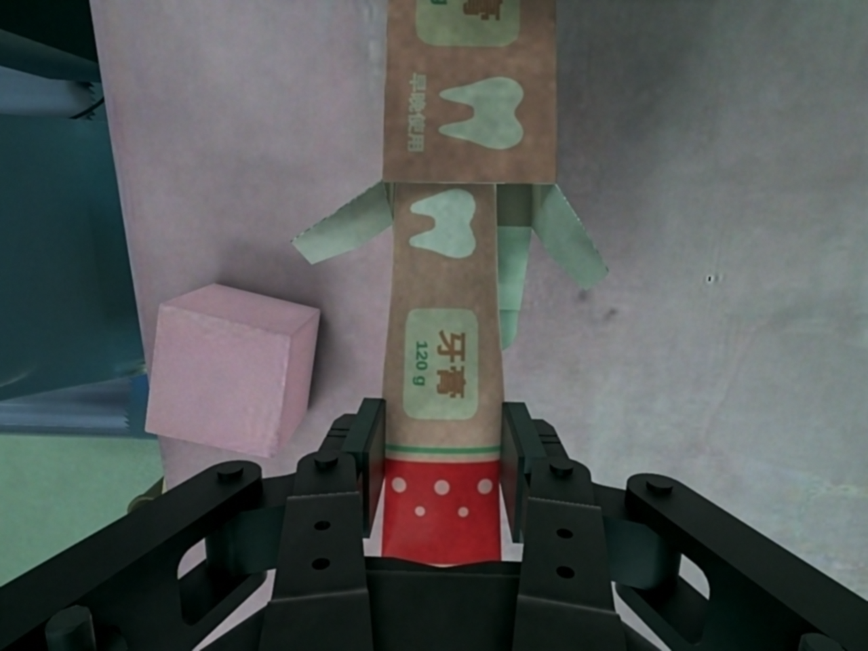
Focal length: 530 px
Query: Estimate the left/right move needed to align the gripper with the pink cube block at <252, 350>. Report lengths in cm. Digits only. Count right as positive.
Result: -9.8
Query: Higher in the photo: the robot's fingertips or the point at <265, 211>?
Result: the point at <265, 211>
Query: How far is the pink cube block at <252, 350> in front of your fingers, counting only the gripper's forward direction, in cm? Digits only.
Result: 11.9
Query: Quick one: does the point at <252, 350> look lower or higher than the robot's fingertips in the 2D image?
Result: higher
